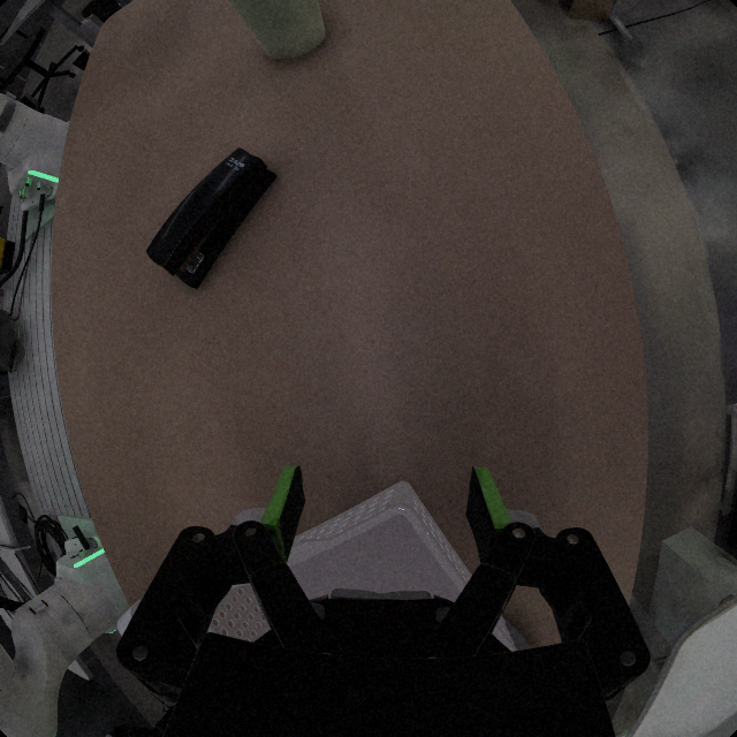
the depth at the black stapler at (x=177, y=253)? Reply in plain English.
Its depth is about 22.9 cm.
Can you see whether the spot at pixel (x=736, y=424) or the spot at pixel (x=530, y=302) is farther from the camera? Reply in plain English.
The spot at pixel (x=736, y=424).
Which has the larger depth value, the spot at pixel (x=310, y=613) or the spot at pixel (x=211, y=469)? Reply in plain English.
The spot at pixel (x=211, y=469), I'd say.
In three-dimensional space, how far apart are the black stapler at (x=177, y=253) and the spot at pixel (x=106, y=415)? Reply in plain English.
20.4 cm or so.
